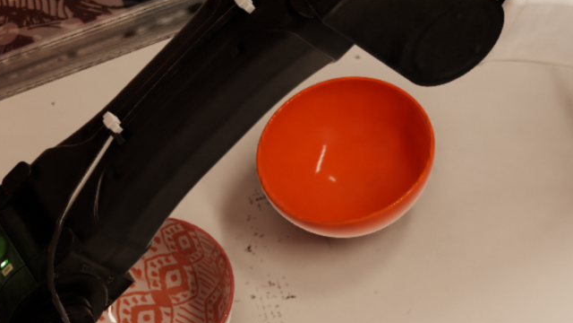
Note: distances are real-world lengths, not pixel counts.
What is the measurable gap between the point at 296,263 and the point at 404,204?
9.4 centimetres

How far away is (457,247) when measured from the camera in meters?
1.72

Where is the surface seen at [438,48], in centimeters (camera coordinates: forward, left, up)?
(142.2, -7.9, 5.9)

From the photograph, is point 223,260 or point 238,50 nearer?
point 238,50

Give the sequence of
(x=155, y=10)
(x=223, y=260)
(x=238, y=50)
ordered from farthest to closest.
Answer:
1. (x=155, y=10)
2. (x=223, y=260)
3. (x=238, y=50)

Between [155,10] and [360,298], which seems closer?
[360,298]

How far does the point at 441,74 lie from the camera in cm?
143.9

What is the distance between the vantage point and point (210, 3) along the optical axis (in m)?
1.41

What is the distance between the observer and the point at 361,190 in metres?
1.75

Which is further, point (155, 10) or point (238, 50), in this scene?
point (155, 10)

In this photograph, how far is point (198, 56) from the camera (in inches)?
55.04

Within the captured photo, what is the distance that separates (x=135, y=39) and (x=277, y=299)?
0.28 m

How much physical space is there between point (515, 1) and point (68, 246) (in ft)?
0.89

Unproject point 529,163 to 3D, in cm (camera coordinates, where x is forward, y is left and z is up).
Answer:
(174.6, -15.6, -0.1)

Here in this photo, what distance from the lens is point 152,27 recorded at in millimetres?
1928

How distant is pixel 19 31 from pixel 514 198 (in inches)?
15.76

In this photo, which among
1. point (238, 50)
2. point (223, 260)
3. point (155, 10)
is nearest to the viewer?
point (238, 50)

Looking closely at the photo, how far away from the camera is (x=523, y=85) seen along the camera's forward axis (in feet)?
5.85

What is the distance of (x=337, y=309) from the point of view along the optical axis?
1.71 meters

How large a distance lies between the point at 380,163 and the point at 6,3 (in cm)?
31.4

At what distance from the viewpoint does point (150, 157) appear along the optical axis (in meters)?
1.40

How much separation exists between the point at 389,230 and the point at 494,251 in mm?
71

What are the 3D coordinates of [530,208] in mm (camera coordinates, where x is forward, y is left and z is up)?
(1727, -155, -30)
